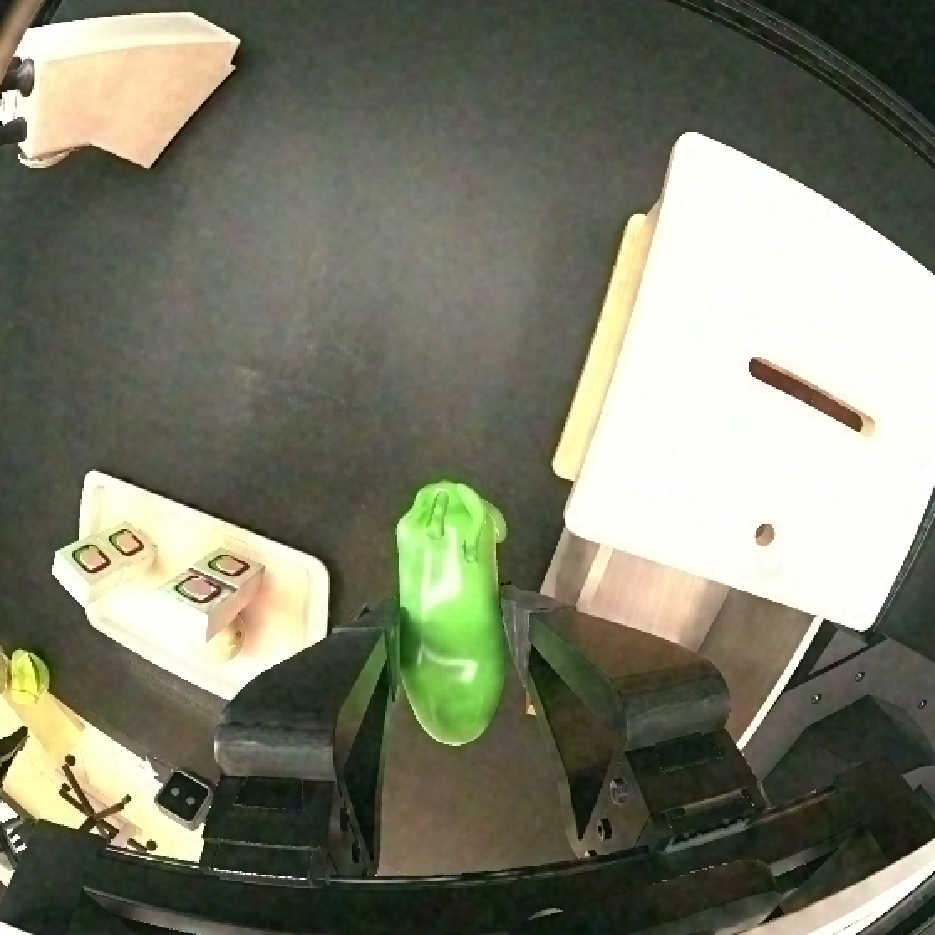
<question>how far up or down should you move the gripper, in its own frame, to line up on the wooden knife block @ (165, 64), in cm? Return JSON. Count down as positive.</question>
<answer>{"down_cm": -25.0}</answer>
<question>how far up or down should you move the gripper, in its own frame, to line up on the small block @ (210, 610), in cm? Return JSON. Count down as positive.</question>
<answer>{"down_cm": 6.6}</answer>
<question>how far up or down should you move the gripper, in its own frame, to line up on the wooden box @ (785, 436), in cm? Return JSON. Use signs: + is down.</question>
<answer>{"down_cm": -5.0}</answer>
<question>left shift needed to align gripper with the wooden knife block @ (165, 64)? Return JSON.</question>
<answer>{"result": true}</answer>
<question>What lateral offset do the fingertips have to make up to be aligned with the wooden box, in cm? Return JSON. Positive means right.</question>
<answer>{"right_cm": 11.6}</answer>
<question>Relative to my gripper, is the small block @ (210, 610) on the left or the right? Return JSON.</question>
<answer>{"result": "left"}</answer>
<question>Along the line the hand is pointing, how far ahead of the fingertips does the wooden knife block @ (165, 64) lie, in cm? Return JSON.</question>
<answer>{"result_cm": 15.9}</answer>
